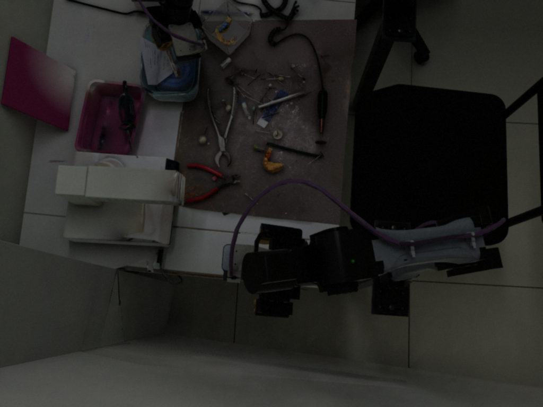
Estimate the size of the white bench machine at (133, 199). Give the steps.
Actual span ~ 25.2 cm
Edge pixels: (57, 195), (183, 203)
Apparent span = sqrt((183 - 57)**2 + (203 - 195)**2) = 126 px
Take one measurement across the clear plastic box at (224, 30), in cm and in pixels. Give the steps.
Actual span ~ 10.5 cm
Edge pixels: (212, 43), (243, 11)
Apparent span = sqrt((243 - 212)**2 + (43 - 11)**2) = 45 px
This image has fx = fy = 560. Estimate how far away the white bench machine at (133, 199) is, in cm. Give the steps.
Distance = focal length * actual span / apparent span = 560 * 25.2 / 126 = 112.0 cm
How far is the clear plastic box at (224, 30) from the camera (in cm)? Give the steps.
Distance = focal length * actual span / apparent span = 560 * 10.5 / 45 = 130.7 cm
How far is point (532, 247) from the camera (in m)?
1.973
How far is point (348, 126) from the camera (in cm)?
206.4
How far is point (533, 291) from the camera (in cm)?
194.5
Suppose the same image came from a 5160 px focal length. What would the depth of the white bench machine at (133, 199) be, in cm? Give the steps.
Distance = focal length * actual span / apparent span = 5160 * 25.2 / 126 = 1032.0 cm
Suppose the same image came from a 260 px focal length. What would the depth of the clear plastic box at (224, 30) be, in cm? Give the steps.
Distance = focal length * actual span / apparent span = 260 * 10.5 / 45 = 60.7 cm
